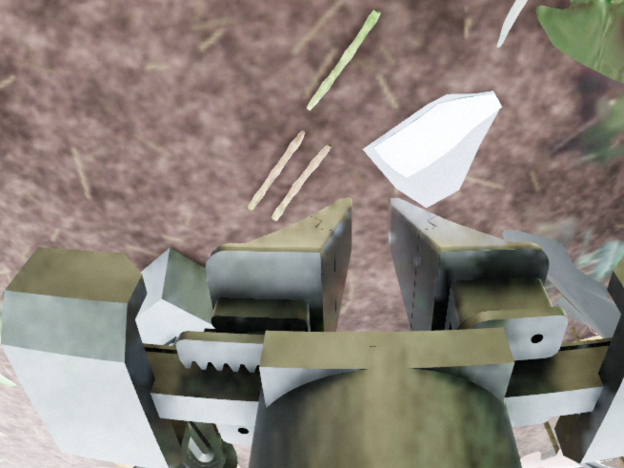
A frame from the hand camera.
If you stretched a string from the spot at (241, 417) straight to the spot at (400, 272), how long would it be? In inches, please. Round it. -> It's about 3 in.
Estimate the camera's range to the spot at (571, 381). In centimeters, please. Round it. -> Approximately 12 cm.
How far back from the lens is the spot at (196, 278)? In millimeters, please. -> The spot at (196, 278) sits about 467 mm away.
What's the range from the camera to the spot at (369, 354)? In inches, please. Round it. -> Around 4 in.
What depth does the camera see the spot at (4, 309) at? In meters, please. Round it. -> I'd estimate 0.11 m.
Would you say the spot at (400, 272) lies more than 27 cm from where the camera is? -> no
